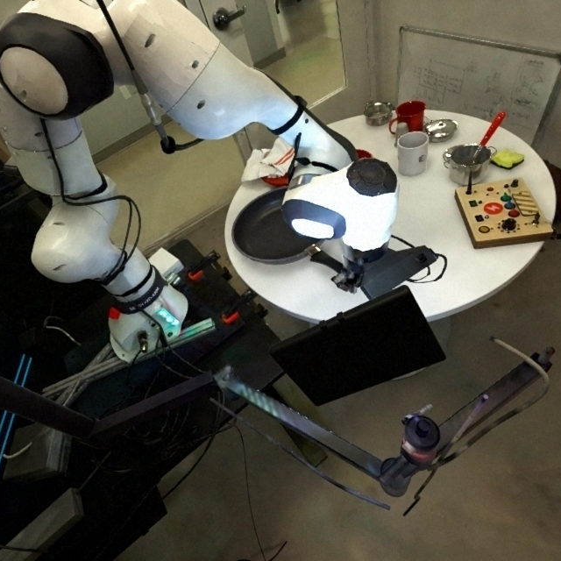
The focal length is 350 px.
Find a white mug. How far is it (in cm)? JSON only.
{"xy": [408, 154], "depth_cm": 100.2}
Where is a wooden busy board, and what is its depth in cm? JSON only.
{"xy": [519, 222], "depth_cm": 81.4}
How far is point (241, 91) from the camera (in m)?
0.44
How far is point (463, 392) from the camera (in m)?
1.32
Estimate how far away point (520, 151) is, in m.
0.98
